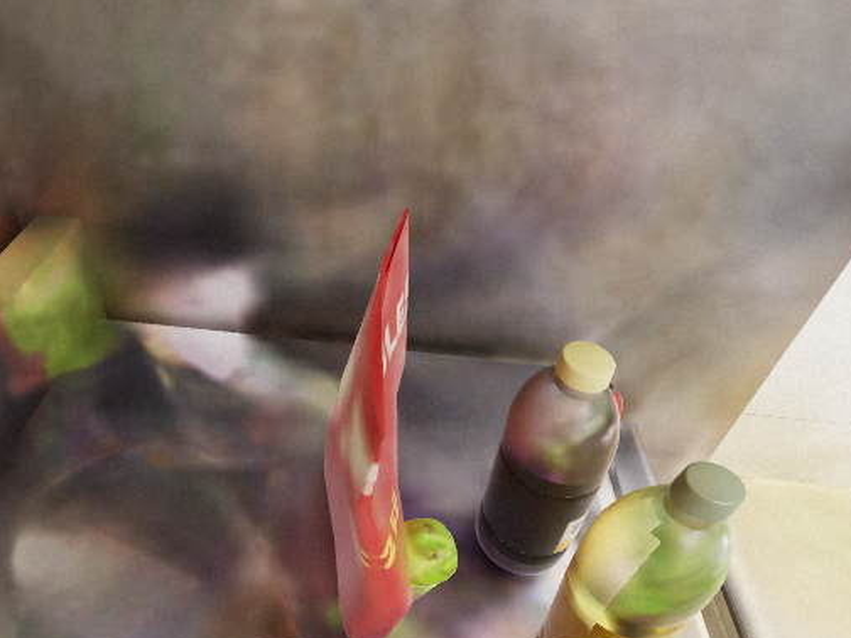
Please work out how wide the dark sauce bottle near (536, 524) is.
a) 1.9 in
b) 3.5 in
b)
